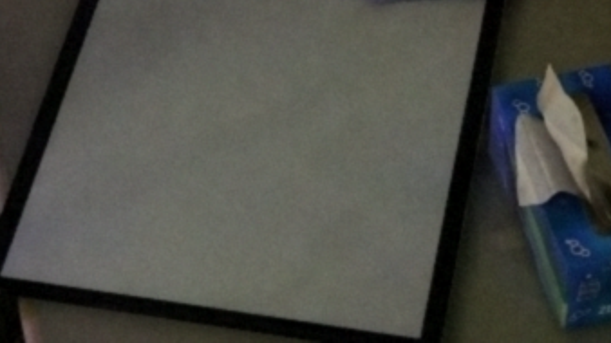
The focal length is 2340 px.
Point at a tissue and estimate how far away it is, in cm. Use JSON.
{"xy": [539, 141], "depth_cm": 214.9}
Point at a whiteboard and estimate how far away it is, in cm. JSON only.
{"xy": [326, 118], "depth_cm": 229.7}
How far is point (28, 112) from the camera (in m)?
2.33
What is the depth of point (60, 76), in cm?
234.4
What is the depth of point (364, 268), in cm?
216.7
